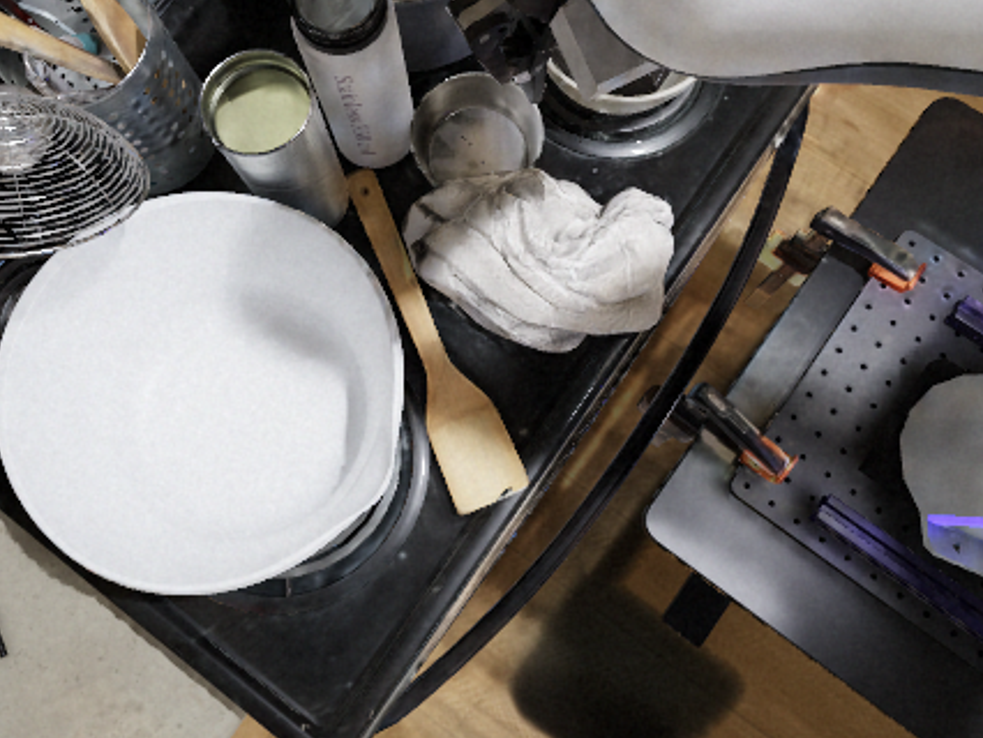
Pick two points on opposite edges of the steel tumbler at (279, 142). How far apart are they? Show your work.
Real size ≈ 7.0 cm
Edge pixels: (233, 166), (322, 121)
Size in pixels = √((322 − 233)² + (166 − 121)²) = 100 px
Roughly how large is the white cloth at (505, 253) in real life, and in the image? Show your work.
Real size ≈ 21.2 cm
Edge pixels: (403, 234), (664, 283)
Size in pixels = √((664 − 403)² + (283 − 234)²) = 266 px
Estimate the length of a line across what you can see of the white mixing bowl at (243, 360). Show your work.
Real size ≈ 28.0 cm
Edge pixels: (18, 499), (383, 288)
Size in pixels = √((383 − 18)² + (499 − 288)²) = 422 px
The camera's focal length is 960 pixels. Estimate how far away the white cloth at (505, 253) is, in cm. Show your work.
Distance from the camera = focal length × real size ÷ size in pixels = 960 × 21.2 ÷ 266 = 76.5 cm
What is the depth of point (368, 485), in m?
0.642
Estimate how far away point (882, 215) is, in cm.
91.5
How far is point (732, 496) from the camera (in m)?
0.857
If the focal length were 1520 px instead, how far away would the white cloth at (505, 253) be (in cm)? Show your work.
Distance from the camera = focal length × real size ÷ size in pixels = 1520 × 21.2 ÷ 266 = 121.1 cm
